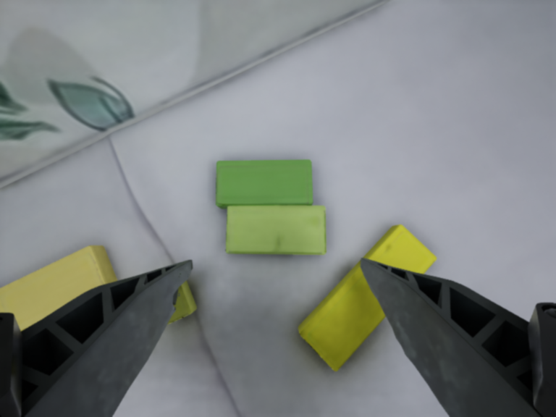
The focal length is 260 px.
> From where this photo was taken, how far away is the long yellow block at (x=352, y=309)? Give it in inches. Tell me briefly.
Estimated at 5.9 in.
> Which has more distance from the camera: the spot at (x=162, y=301) or the spot at (x=253, y=198)? Tell me briefly.
The spot at (x=253, y=198).
> what is distance of the light green block at (x=263, y=228) to the camera
Give it in inches. Tell me briefly.
6.2 in, roughly.
> From this vantage point, how far off is the spot at (x=521, y=195)? Give it in inches. Answer in a sentence.
Its depth is about 6.9 in.
> Can you measure the light green block at (x=263, y=228) to the long yellow block at (x=352, y=309)? Give it in inches. Answer in a sentence.
It comes to 2.8 in.
